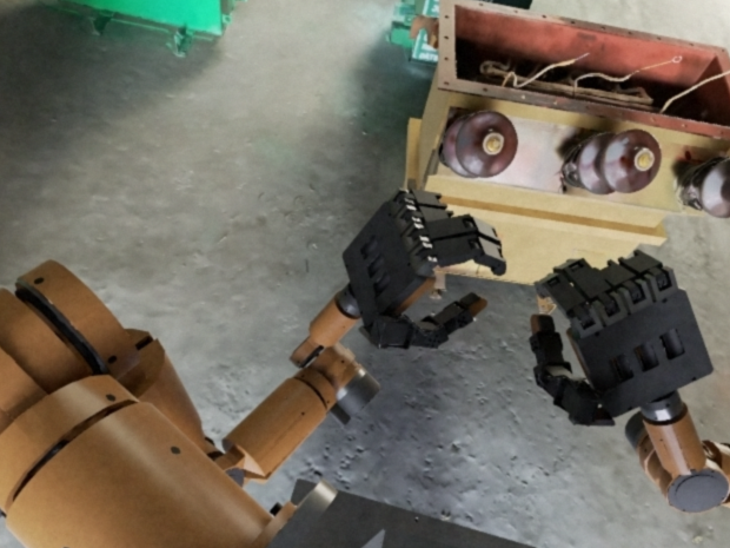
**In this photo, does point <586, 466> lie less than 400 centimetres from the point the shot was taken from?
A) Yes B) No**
A

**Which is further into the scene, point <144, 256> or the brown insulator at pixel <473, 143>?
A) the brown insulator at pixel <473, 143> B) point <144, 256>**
B

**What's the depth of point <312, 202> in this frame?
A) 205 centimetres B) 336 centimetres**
A

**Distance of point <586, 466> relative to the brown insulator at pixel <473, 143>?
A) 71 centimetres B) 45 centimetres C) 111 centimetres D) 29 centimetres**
C

